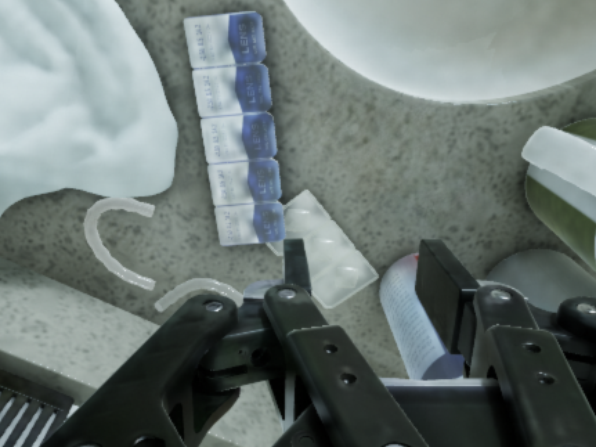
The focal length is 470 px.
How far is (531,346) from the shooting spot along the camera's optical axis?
0.097 m

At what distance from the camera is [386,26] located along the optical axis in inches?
14.77

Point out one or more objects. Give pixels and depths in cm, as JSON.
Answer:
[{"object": "clear retainer", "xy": [187, 288], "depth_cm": 33.5}]

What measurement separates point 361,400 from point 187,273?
27.5 centimetres

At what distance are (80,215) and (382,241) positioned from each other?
21.1 cm

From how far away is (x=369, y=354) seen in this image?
0.373 m

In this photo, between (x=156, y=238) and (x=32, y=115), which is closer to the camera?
(x=32, y=115)

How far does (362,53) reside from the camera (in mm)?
352

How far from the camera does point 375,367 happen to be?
0.378 m

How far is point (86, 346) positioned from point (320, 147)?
0.653 ft

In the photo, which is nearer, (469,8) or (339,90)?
(339,90)

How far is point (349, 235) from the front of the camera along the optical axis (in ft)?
1.088

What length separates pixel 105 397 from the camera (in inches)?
3.30

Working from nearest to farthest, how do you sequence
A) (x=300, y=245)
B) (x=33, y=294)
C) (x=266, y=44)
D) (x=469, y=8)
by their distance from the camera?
(x=300, y=245), (x=266, y=44), (x=33, y=294), (x=469, y=8)

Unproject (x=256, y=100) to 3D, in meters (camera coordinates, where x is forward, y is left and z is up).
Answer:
(0.283, 0.026, 0.075)

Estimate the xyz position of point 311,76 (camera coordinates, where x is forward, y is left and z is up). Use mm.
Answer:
(288, -8, 91)

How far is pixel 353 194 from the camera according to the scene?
31.9 centimetres

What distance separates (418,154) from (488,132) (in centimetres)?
4.6
